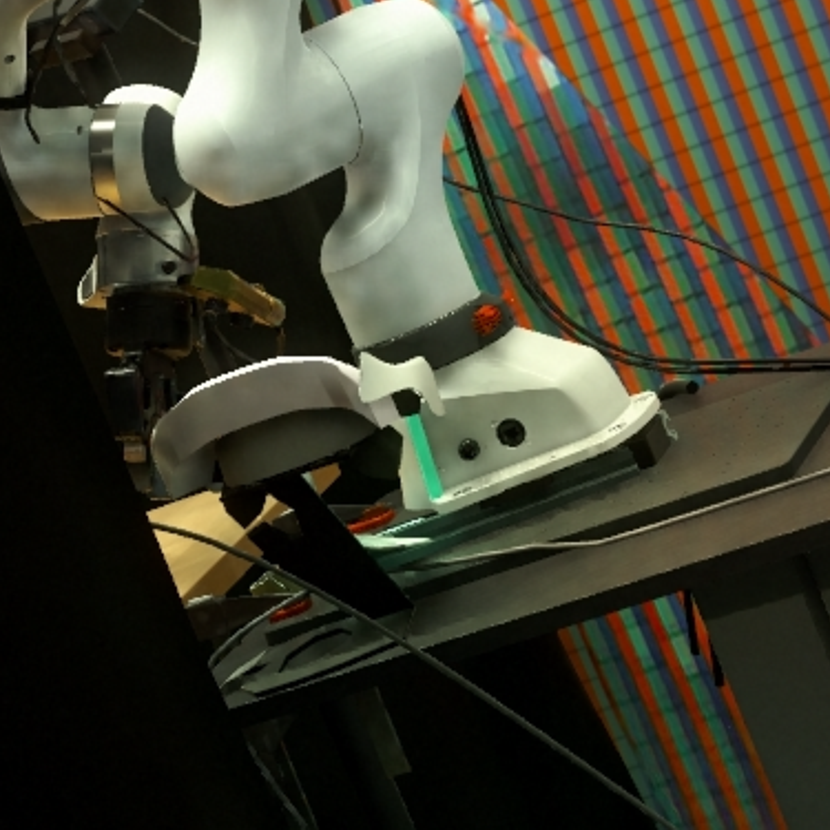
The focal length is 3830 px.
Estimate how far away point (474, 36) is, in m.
3.821
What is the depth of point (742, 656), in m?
2.817
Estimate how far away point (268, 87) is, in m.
2.985
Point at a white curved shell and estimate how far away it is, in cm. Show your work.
Pixel: (246, 434)
Edges: (152, 434), (444, 408)
Size in the image = √((444 - 152)² + (434 - 408)²) = 293 px
Physical size ≈ 22.9 cm
Distance from the camera = focal length × physical size / size in the image = 3830 × 22.9 / 293 = 299.3 cm
